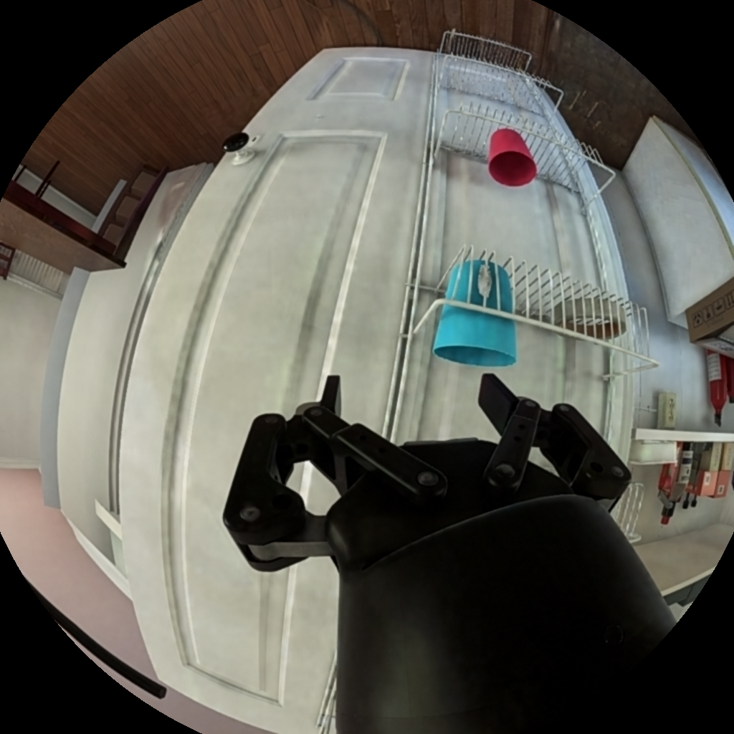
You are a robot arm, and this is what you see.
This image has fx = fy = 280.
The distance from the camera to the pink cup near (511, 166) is 33.2cm.
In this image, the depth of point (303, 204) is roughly 36.4cm.
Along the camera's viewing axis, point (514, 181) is 33.0cm out.
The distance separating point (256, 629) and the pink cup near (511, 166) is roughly 83.8cm.
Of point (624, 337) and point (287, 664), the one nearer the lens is point (287, 664).
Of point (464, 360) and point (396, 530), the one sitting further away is point (464, 360).
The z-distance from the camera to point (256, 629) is 25.9cm.
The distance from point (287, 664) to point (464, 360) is 52.7cm.
